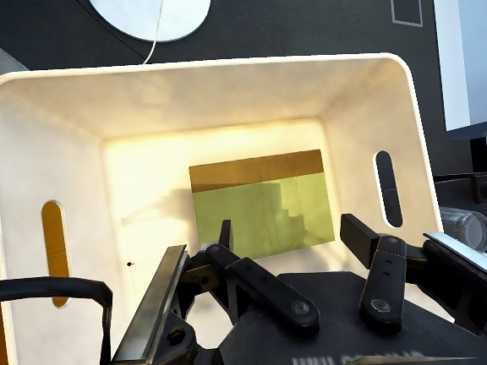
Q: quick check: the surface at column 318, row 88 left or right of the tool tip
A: From what I can see, right.
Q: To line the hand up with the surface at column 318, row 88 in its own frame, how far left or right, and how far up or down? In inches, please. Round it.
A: Shift 2 in right and 5 in up.
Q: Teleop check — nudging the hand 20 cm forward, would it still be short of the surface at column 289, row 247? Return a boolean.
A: False
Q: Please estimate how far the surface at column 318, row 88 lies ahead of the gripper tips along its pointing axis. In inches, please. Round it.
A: 5 in more.
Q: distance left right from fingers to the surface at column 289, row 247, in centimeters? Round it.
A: Looks like 3 cm right.
